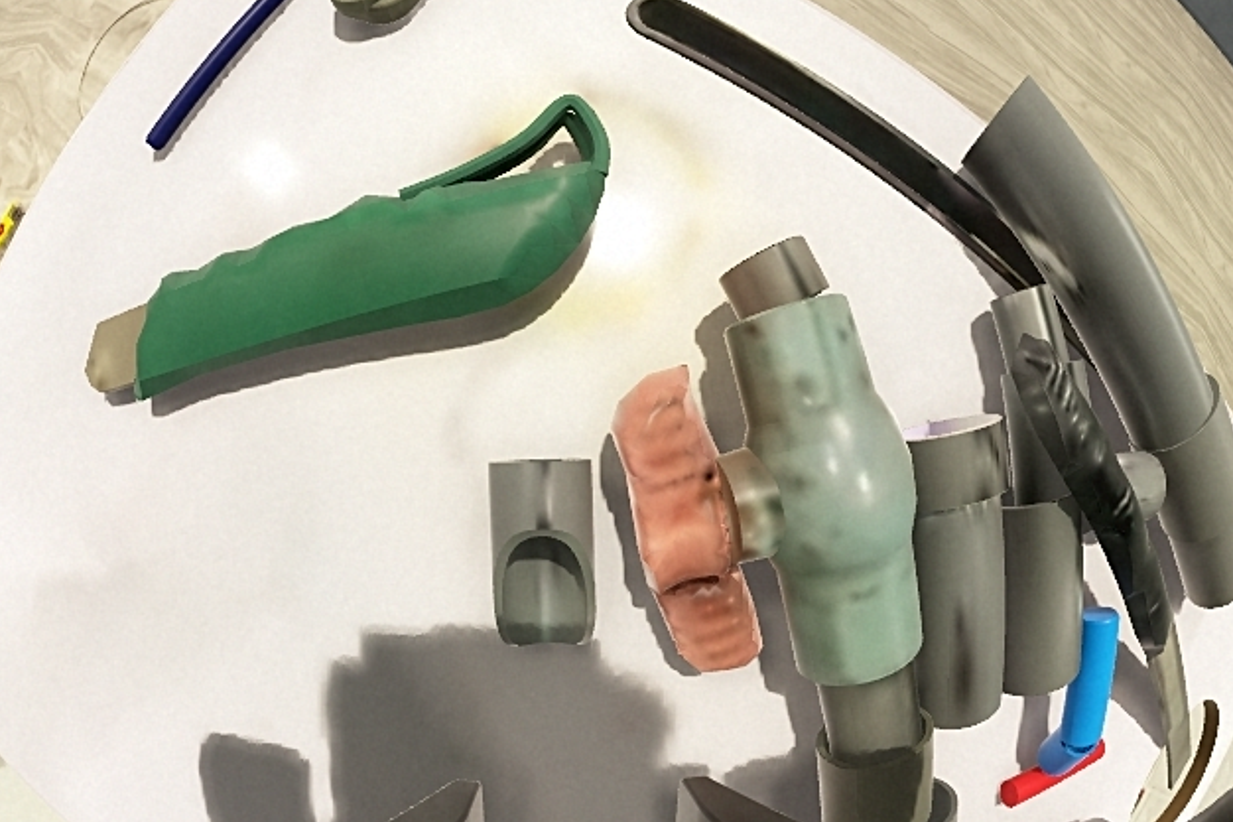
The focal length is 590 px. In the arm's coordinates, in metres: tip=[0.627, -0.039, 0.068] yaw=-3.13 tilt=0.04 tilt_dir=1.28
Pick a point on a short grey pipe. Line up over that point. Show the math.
Short grey pipe: pixel (534, 543)
Going straight down, the gripper lands at: (574, 670)
Error right in the image ≈ -0.010 m
Error up in the image ≈ 0.034 m
Image right, in the arm's axes = (cos(yaw), sin(yaw)) = (cos(-3.13), sin(-3.13)) = (-1.000, -0.012)
Image up, in the arm's axes = (-sin(yaw), cos(yaw)) = (0.012, -1.000)
Move = error right × image right + error up × image up = -0.010 × (-1.000, -0.012) + 0.034 × (0.012, -1.000) = (0.010, -0.034) m
Target = tip + move = (0.627, -0.039) + (0.010, -0.034) = (0.637, -0.073) m
Length of the move = √(0.010² + (-0.034)²) = 0.035 m
Lined up before moving (within 0.02 m)? 0.035 ≥ 0.02, so no
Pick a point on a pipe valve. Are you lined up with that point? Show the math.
Pipe valve: pixel (808, 472)
Going straight down, the gripper lands at: (574, 670)
Error right in the image ≈ 0.045 m
Error up in the image ≈ 0.052 m
Image right, in the arm's axes = (cos(yaw), sin(yaw)) = (cos(-3.13), sin(-3.13)) = (-1.000, -0.012)
Image up, in the arm's axes = (-sin(yaw), cos(yaw)) = (0.012, -1.000)
Move = error right × image right + error up × image up = 0.045 × (-1.000, -0.012) + 0.052 × (0.012, -1.000) = (-0.044, -0.053) m
Target = tip + move = (0.627, -0.039) + (-0.044, -0.053) = (0.583, -0.092) m
Length of the move = √((-0.044)² + (-0.053)²) = 0.069 m
Lined up (within 0.02 m)? 0.069 ≥ 0.02, so no
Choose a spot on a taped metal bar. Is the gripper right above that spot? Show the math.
Taped metal bar: pixel (1117, 505)
Going straight down, the gripper lands at: (574, 670)
Error right in the image ≈ 0.137 m
Error up in the image ≈ 0.038 m
Image right, in the arm's axes = (cos(yaw), sin(yaw)) = (cos(-3.13), sin(-3.13)) = (-1.000, -0.012)
Image up, in the arm's axes = (-sin(yaw), cos(yaw)) = (0.012, -1.000)
Move = error right × image right + error up × image up = 0.137 × (-1.000, -0.012) + 0.038 × (0.012, -1.000) = (-0.137, -0.040) m
Target = tip + move = (0.627, -0.039) + (-0.137, -0.040) = (0.490, -0.079) m
Length of the move = √((-0.137)² + (-0.040)²) = 0.143 m
Lined up (within 0.02 m)? 0.143 ≥ 0.02, so no
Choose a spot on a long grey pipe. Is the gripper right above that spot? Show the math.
Long grey pipe: pixel (1174, 416)
Going straight down, the gripper lands at: (574, 670)
Error right in the image ≈ 0.185 m
Error up in the image ≈ 0.060 m
Image right, in the arm's axes = (cos(yaw), sin(yaw)) = (cos(-3.13), sin(-3.13)) = (-1.000, -0.012)
Image up, in the arm's axes = (-sin(yaw), cos(yaw)) = (0.012, -1.000)
Move = error right × image right + error up × image up = 0.185 × (-1.000, -0.012) + 0.060 × (0.012, -1.000) = (-0.184, -0.062) m
Target = tip + move = (0.627, -0.039) + (-0.184, -0.062) = (0.443, -0.101) m
Length of the move = √((-0.184)² + (-0.062)²) = 0.194 m
Lined up (within 0.02 m)? 0.194 ≥ 0.02, so no
